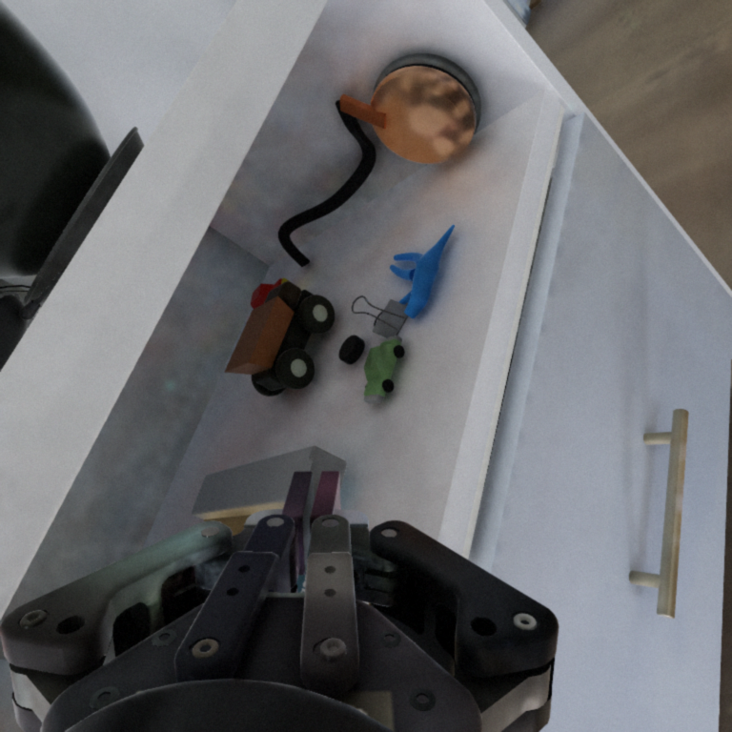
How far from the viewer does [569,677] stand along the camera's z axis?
294 millimetres

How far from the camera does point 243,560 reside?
138 millimetres

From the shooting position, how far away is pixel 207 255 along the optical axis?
0.694m

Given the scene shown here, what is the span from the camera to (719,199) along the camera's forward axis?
2.419 feet

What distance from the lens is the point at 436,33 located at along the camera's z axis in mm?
389

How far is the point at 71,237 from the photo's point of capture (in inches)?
15.29

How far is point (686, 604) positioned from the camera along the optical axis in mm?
382

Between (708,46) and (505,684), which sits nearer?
(505,684)

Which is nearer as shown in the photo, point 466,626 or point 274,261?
point 466,626

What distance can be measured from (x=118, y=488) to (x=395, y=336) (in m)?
0.392

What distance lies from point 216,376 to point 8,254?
11.93 inches

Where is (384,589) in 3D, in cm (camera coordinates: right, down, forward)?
(0.5, 6.5, 15.7)

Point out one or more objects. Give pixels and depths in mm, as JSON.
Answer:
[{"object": "blue toy dinosaur", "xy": [424, 285], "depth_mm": 375}, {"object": "green toy car", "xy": [381, 365], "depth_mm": 361}, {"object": "toy truck", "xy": [262, 339], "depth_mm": 444}, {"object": "black cap", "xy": [349, 353], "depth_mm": 416}, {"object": "grey binder clip", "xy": [396, 315], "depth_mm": 394}, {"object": "round copper-brown disc", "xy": [425, 115], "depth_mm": 417}]

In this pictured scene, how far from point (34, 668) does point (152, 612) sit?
0.097 ft

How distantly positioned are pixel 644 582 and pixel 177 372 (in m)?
0.522

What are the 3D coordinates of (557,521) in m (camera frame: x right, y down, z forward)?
(0.109, 0.089, 0.308)

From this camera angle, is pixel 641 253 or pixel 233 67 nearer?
pixel 233 67

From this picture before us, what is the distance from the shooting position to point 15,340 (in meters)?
0.374
